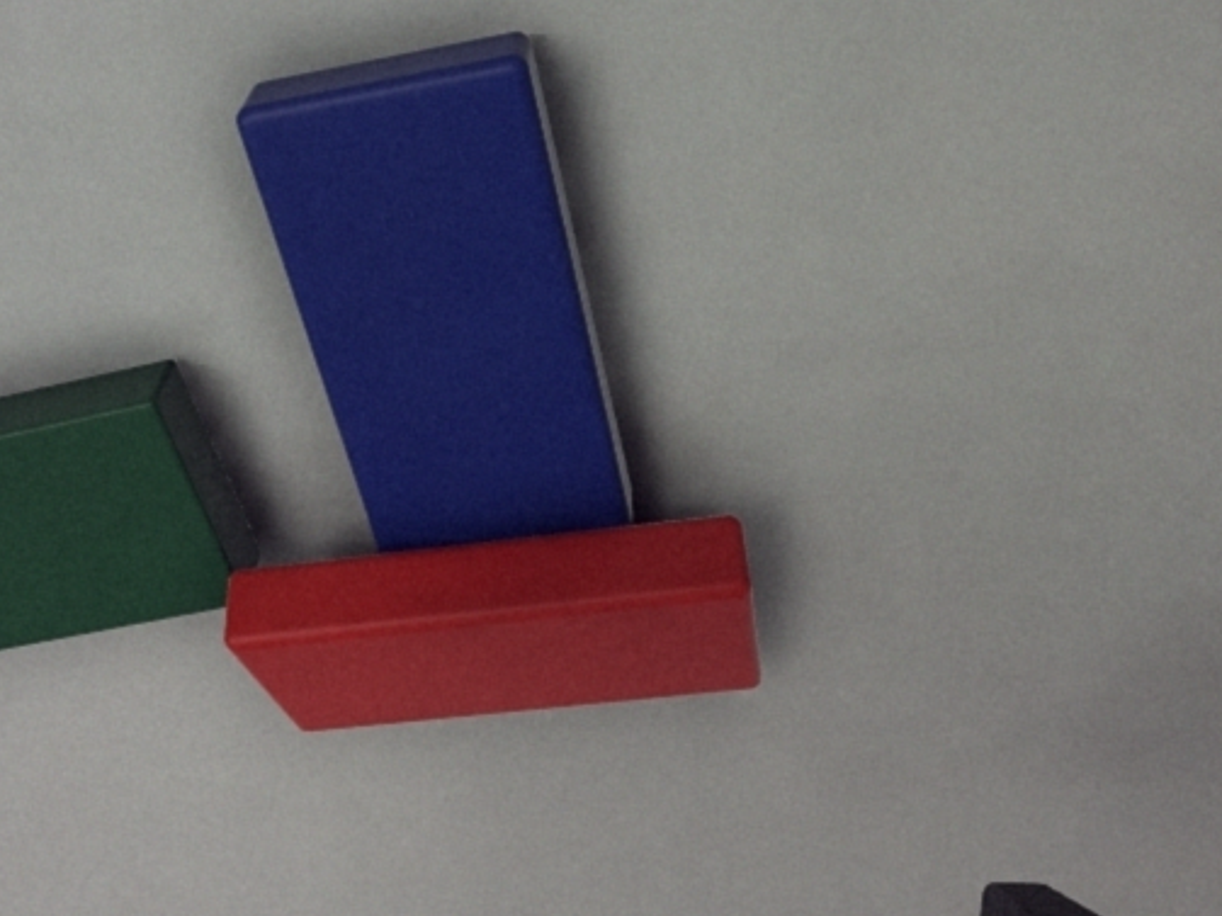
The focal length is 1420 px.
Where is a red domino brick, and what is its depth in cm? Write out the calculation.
Location: (645, 601)
Endpoints: (236, 657), (752, 600)
Span in the image = √((752 - 236)² + (657 - 600)²) = 519 px
Actual span ≈ 4.1 cm
Depth = focal length × actual span / span in the image = 1420 × 4.1 / 519 = 11.2 cm
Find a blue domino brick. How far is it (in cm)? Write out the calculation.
Location: (368, 205)
Endpoints: (306, 334), (582, 272)
Span in the image = √((582 - 306)² + (334 - 272)²) = 283 px
Actual span ≈ 2.2 cm
Depth = focal length × actual span / span in the image = 1420 × 2.2 / 283 = 11.0 cm
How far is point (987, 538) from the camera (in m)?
0.124
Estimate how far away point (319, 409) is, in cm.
12.1
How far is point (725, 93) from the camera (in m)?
0.106
